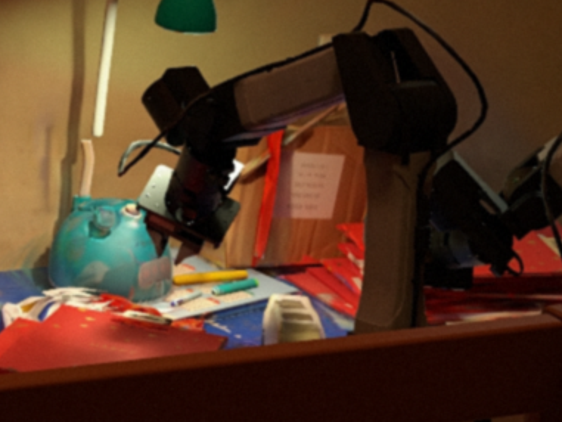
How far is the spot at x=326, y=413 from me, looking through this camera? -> 2.40m
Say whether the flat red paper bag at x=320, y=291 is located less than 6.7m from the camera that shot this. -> yes
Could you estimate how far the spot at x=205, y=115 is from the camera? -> 3.23m
